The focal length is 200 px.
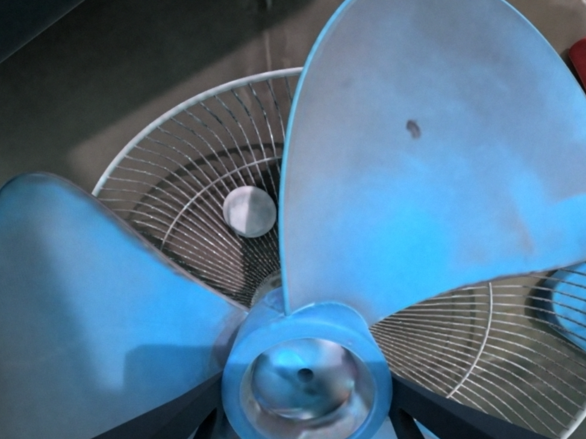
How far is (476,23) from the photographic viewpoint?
3.15 inches

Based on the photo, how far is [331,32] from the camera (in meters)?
0.067

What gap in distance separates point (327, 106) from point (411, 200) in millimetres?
58

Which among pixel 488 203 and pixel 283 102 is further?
pixel 283 102

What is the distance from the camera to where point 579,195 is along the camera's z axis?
98 millimetres

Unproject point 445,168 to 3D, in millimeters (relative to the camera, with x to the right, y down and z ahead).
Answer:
(70, -23, 93)

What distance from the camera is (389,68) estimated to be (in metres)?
0.077

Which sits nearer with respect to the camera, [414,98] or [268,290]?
[414,98]

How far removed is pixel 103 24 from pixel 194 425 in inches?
11.05

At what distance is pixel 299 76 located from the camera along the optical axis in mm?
167

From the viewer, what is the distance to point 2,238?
96 mm

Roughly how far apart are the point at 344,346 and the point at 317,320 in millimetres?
16

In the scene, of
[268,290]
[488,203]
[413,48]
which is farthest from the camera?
[268,290]

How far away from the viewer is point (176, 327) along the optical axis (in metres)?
0.104

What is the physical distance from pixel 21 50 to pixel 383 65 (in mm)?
301

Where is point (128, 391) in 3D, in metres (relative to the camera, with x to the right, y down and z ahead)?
(-0.088, 0.092, 0.100)

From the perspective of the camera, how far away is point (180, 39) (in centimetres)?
16.4
